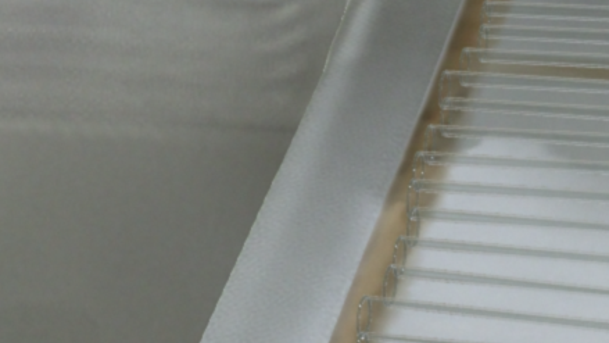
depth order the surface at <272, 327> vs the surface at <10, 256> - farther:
surface at <10, 256>
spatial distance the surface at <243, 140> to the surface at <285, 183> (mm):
99
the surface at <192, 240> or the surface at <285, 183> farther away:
surface at <192, 240>
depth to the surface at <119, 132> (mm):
664
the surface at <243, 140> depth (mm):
650
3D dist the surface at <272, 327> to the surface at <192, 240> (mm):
177
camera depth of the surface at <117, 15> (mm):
664
